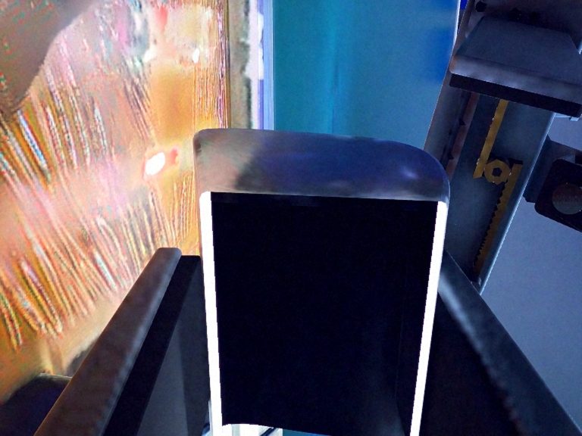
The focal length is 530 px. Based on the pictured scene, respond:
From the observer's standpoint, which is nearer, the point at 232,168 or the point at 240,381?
the point at 232,168

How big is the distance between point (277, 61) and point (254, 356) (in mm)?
319

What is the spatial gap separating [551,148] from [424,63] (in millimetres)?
998

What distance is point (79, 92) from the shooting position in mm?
201

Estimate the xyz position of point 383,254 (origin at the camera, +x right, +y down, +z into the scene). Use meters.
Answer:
(0.016, 0.006, 0.093)

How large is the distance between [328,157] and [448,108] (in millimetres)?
160

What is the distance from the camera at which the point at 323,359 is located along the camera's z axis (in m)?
0.106

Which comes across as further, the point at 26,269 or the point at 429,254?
the point at 26,269

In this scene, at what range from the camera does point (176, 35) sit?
0.255 meters

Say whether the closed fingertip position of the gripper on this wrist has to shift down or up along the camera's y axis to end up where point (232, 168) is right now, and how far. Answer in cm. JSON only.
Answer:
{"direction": "up", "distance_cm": 2.5}

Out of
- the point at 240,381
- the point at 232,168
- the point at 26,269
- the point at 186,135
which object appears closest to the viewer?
the point at 232,168

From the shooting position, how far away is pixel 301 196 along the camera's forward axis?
65mm

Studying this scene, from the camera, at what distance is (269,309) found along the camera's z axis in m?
0.104

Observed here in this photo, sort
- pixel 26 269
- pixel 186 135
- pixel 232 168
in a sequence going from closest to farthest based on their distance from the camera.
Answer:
pixel 232 168
pixel 26 269
pixel 186 135

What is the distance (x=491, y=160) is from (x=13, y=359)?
19.7cm

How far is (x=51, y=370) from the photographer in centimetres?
20.6

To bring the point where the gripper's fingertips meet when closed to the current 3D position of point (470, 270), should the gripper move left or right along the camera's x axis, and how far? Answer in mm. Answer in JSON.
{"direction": "right", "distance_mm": 79}

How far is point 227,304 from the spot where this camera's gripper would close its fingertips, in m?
0.020

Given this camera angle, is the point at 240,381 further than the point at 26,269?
No

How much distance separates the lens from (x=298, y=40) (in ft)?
1.399

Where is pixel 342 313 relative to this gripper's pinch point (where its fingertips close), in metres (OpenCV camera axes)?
(0.008, 0.000, 0.010)

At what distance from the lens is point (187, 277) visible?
7.8cm

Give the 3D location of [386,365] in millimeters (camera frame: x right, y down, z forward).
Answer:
(18, 28, 100)

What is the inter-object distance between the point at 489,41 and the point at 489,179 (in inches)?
3.53

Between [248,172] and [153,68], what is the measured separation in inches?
7.59

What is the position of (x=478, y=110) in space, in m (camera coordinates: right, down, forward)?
(0.076, -0.044, 0.215)

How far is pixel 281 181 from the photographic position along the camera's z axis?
0.215ft
